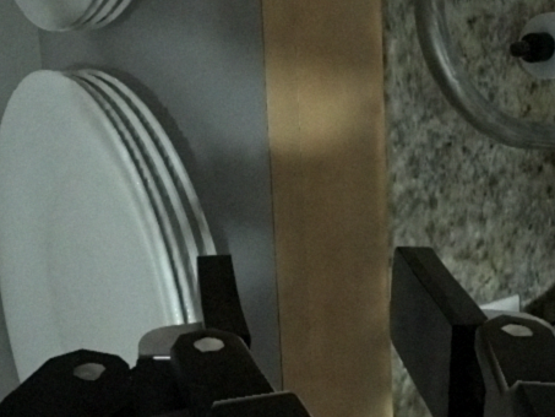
Q: distance camera the point at <228, 412>
A: About 9.8 centimetres
Q: depth from camera for the point at <14, 178>
A: About 49.0 centimetres
Q: Between the point at <188, 395> and the point at <431, 43>, which is further from where the shot was taken?
A: The point at <431, 43>
Q: So how far away from us is the point at <141, 130> in this picture?
A: About 35.8 centimetres
Q: Measure the straight-line distance from the point at <228, 412> to the point at <14, 178>.
A: About 42.6 centimetres
Q: Tell me if the point at <65, 22> is nearer to the camera than 50 centimetres. Write 1 for yes and 0 for no.
A: 1
Q: What's the straight distance from the point at <188, 395> over to the point at <98, 291>?
A: About 33.5 centimetres
